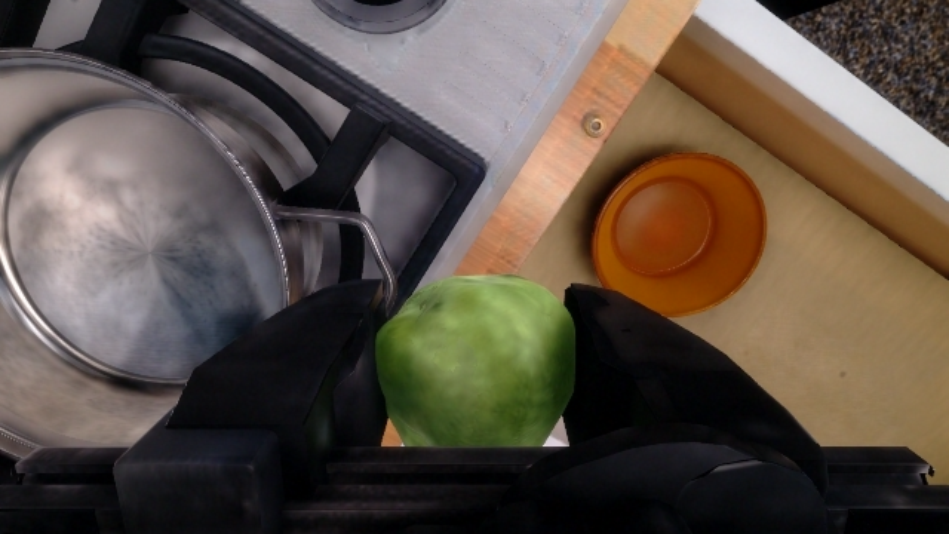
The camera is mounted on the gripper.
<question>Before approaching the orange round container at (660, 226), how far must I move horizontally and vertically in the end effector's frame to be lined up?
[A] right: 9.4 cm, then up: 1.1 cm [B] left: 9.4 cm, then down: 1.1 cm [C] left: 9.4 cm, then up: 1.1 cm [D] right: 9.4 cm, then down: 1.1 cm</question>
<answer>D</answer>
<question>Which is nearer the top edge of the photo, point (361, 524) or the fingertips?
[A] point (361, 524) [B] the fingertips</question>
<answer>B</answer>
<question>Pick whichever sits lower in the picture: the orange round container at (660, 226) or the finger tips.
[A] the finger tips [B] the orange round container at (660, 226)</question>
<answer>A</answer>
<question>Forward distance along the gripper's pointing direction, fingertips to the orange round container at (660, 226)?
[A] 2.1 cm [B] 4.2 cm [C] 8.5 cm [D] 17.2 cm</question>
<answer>D</answer>
